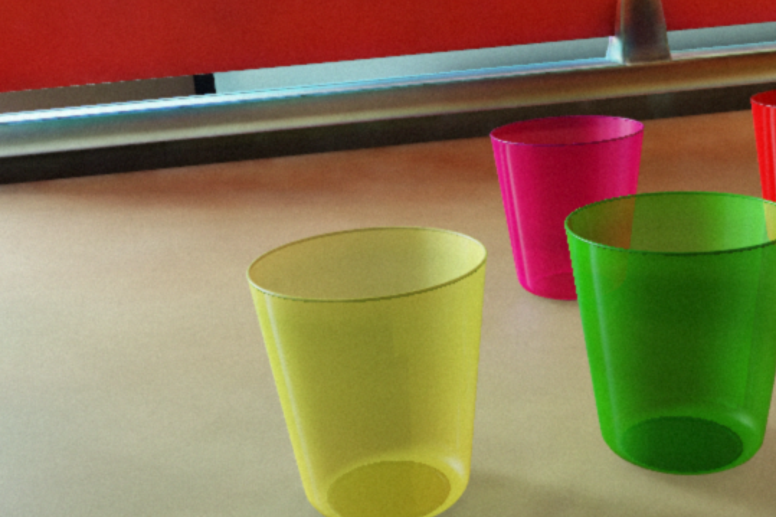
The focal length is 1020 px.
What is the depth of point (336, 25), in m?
0.987
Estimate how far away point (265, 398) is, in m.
0.439
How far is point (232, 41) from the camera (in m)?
0.977
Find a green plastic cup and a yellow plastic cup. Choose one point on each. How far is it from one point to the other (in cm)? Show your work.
Green plastic cup: at (673, 317), depth ≈ 32.1 cm
Yellow plastic cup: at (366, 388), depth ≈ 30.5 cm
Difference across the image ≈ 9.7 cm
Depth difference = 32.1 − 30.5 = 1.6 cm
Distance = √(difference across the image² + depth difference²) = √(9.7² + 1.6²) = 9.8 cm
